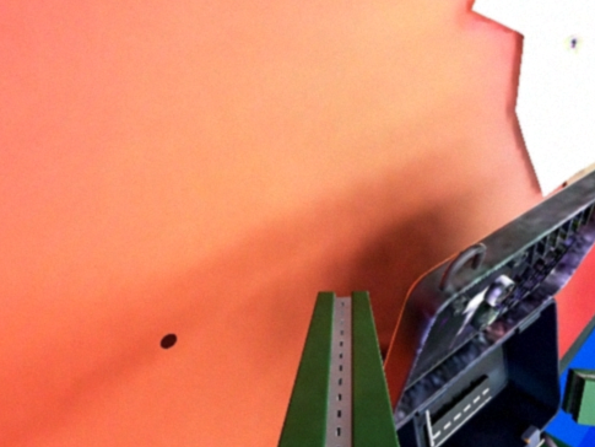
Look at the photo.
The thin black strip sideways from the fingers: how far? Tell me briefly.
About 63 millimetres to the right, I think.
The spot at (395, 103) sideways from the fingers: how far? Tell me briefly.
About 21 millimetres to the right, I think.
The spot at (454, 384) sideways from the fingers: how far? Tell me briefly.
About 58 millimetres to the right, I think.
The spot at (60, 206) sideways from the fingers: how far? Tell me briefly.
About 78 millimetres to the left, I think.
Tell me the distance from the camera to the thin black strip. Tell me briefly.
About 240 millimetres from the camera.
